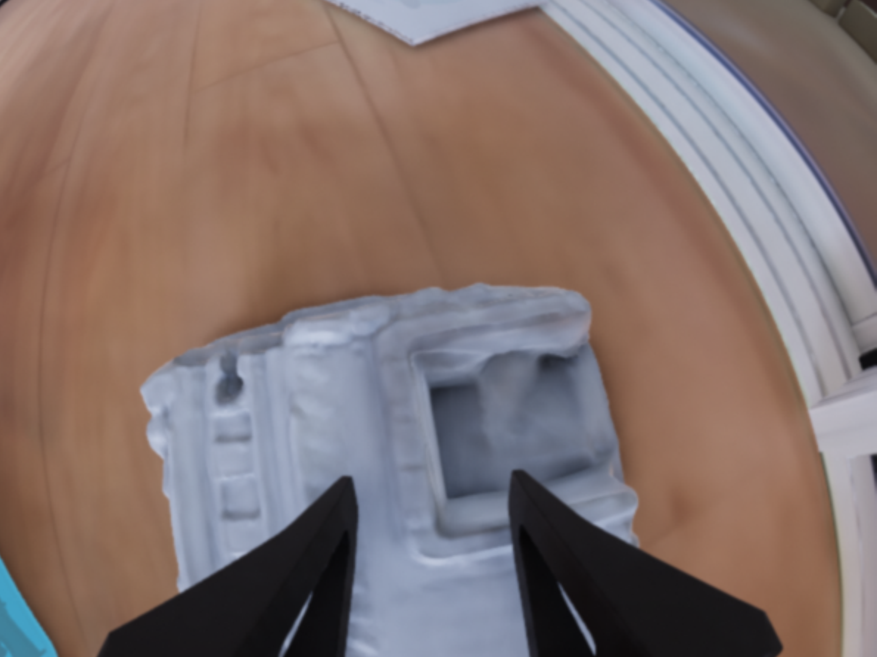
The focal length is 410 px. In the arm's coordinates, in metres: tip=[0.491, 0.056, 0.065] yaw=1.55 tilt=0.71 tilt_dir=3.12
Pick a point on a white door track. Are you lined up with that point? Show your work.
White door track: pixel (770, 223)
Going straight down, the gripper lands at: (432, 489)
Offset right in the picture ~ 0.282 m
Offset up in the picture ~ 0.157 m
Picture right, in the arm's axes = (cos(yaw), sin(yaw)) = (cos(1.55), sin(1.55)) = (0.021, 1.000)
Picture up, in the arm's axes = (-sin(yaw), cos(yaw)) = (-1.000, 0.021)
Move = offset right * picture right + offset up * picture up = 0.282 * (0.021, 1.000) + 0.157 * (-1.000, 0.021) = (-0.151, 0.285) m
Goal = tip + move = (0.491, 0.056) + (-0.151, 0.285) = (0.340, 0.341) m
Length of the move = sqrt((-0.151)**2 + 0.285**2) = 0.323 m
Lined up (within 0.02 m)? 0.323 >= 0.02, so no
